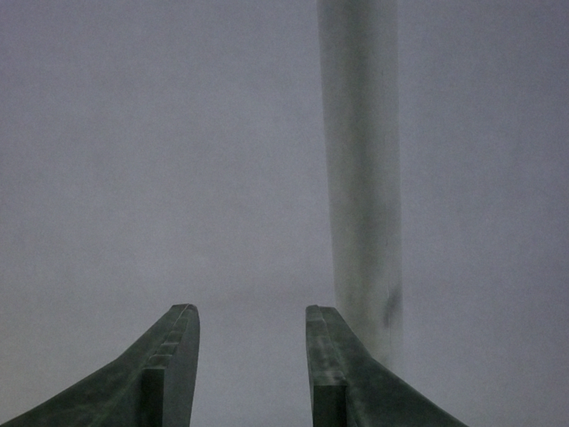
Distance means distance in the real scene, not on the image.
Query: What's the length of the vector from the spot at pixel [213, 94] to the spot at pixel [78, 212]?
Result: The vector from the spot at pixel [213, 94] to the spot at pixel [78, 212] has a length of 6.2 inches.
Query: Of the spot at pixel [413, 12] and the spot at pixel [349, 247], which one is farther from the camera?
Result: From the camera's viewpoint, the farther of the spot at pixel [349, 247] and the spot at pixel [413, 12] is the spot at pixel [413, 12].
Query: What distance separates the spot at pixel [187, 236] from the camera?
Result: By my estimate, the spot at pixel [187, 236] is 21.9 inches from the camera.
